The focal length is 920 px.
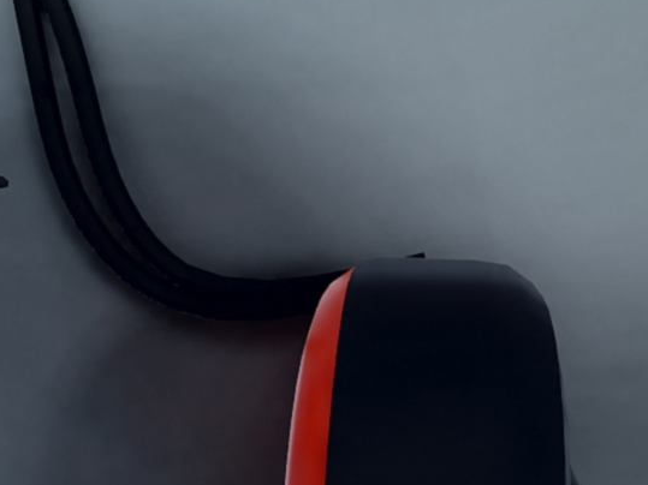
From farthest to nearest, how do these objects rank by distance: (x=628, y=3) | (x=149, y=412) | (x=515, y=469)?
(x=149, y=412)
(x=628, y=3)
(x=515, y=469)

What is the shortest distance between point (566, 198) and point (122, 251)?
0.09 metres

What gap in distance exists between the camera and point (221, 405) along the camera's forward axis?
7.48 inches

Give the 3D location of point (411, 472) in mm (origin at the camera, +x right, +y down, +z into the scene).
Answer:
(11, 28, 110)

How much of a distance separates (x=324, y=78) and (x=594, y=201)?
0.190 ft

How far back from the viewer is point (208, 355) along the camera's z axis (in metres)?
0.19

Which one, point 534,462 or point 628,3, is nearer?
point 534,462

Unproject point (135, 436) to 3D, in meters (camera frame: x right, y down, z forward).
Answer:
(-0.039, 0.040, 0.193)

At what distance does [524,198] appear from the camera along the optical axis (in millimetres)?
178

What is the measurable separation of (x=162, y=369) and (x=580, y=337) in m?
0.09

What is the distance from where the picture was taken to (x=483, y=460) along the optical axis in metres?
0.11

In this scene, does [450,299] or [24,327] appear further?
[24,327]

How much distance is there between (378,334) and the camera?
121mm

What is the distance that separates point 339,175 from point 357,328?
0.06 m

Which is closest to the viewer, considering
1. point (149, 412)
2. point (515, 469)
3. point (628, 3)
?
point (515, 469)

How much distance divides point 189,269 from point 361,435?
7.5 centimetres

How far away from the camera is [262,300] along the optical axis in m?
0.17

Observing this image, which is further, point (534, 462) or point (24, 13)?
point (24, 13)

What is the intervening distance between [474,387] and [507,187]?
0.07m

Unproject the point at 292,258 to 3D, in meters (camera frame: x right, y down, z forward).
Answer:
(-0.006, 0.003, 0.185)

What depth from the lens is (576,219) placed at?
0.582 feet

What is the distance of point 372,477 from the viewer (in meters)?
0.11

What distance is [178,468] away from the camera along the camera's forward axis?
193 millimetres
